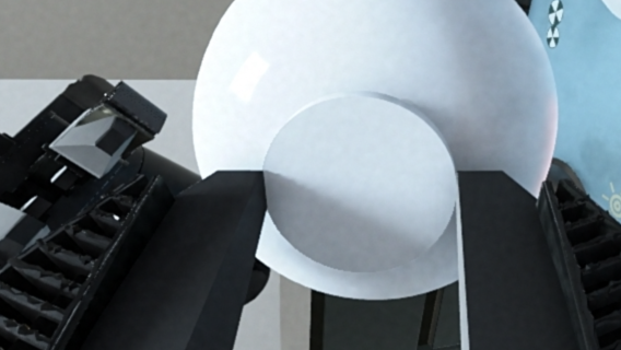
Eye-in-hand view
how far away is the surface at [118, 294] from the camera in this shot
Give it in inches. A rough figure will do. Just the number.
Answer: 3
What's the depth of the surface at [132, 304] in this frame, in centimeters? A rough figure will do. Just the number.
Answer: 8
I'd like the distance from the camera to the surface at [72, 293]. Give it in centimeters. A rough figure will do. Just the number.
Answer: 8
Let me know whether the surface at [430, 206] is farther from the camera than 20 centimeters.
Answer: no
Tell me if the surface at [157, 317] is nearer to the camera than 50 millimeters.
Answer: no
